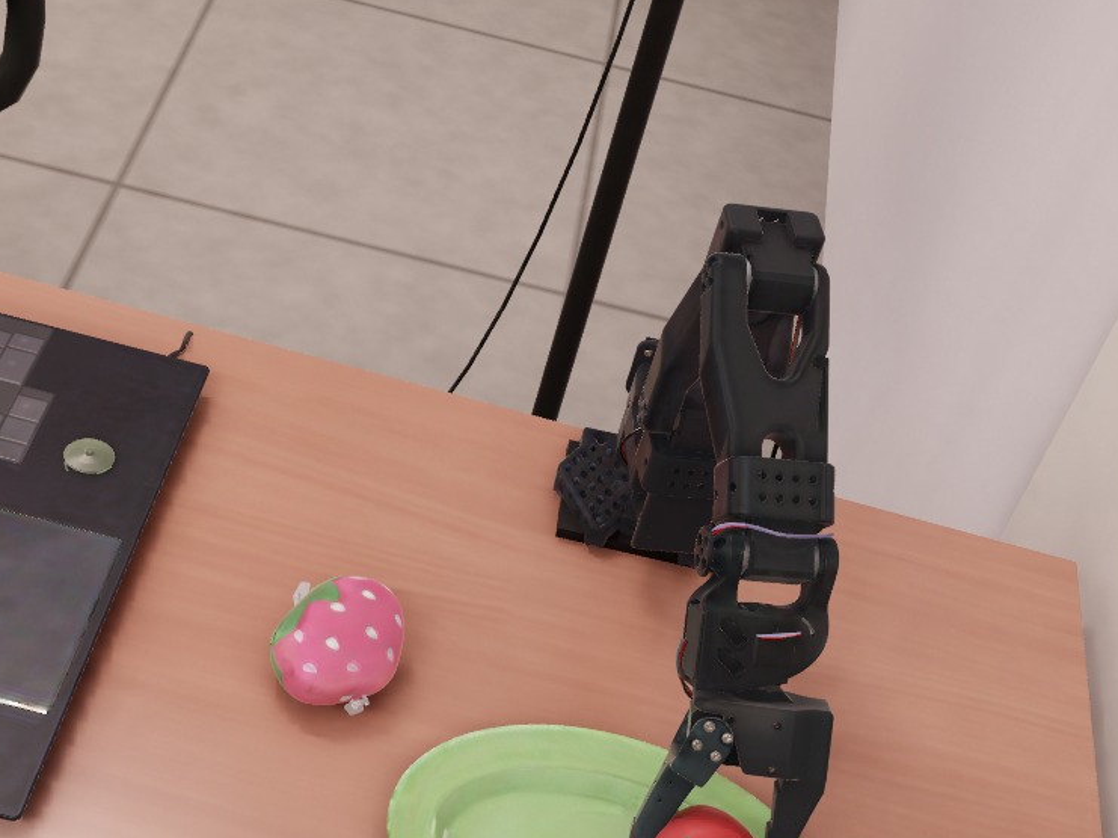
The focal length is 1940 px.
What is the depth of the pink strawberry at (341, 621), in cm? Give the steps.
Real size ~ 7.0 cm
Endpoints: (320, 704), (354, 576)
Apparent size = sqrt((354 - 320)**2 + (704 - 576)**2) = 132 px
Depth = focal length * real size / apparent size = 1940 * 7.0 / 132 = 102.9 cm
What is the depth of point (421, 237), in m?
2.546
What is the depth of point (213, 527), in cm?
106.8
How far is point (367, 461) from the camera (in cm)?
113.3
